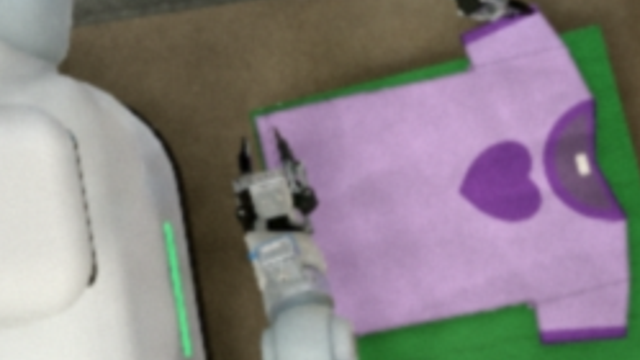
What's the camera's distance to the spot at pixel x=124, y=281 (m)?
The spot at pixel x=124, y=281 appears at a camera distance of 1.25 m.
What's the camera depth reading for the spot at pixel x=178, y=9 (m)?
From the viewpoint of this photo, the spot at pixel x=178, y=9 is 2.10 m away.
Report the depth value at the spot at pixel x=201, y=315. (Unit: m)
The distance between the lens and the spot at pixel x=201, y=315 is 1.93 m.
